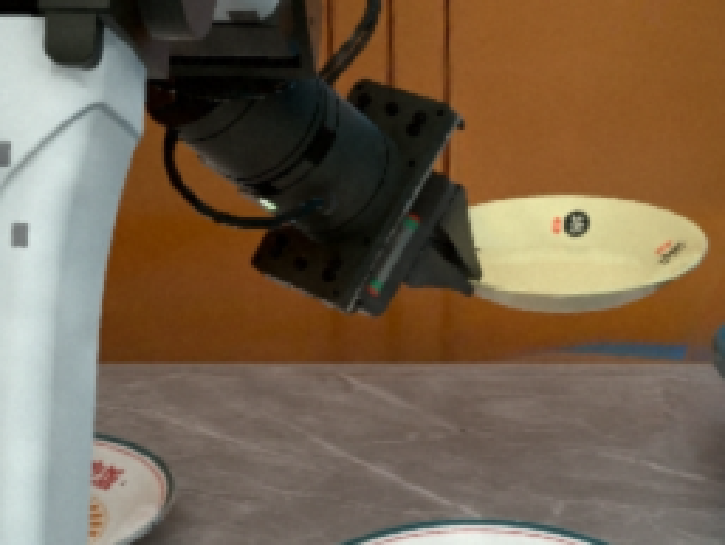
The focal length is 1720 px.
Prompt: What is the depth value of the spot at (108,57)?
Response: 37.7 cm

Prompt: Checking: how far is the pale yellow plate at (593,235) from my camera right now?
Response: 92.3 cm

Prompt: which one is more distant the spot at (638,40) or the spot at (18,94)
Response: The spot at (638,40)

